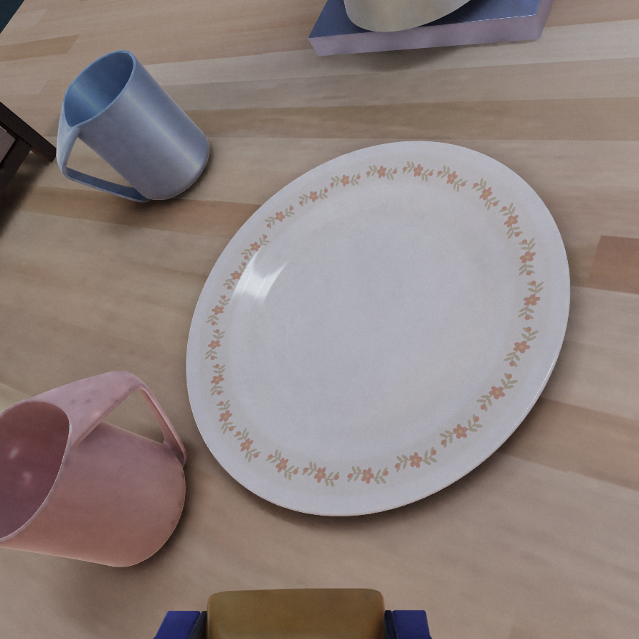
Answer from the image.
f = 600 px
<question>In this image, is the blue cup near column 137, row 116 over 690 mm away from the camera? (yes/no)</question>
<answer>no</answer>
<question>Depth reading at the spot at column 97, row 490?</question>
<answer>325 mm or so.</answer>
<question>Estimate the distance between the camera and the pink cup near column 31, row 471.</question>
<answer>Depth: 375 mm.</answer>
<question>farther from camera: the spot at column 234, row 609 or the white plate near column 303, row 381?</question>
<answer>It would be the white plate near column 303, row 381.</answer>
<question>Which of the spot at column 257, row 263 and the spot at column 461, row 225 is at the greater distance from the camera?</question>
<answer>The spot at column 257, row 263 sits farther back.</answer>
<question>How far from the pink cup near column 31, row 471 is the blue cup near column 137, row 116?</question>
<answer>I'd say 273 mm.</answer>
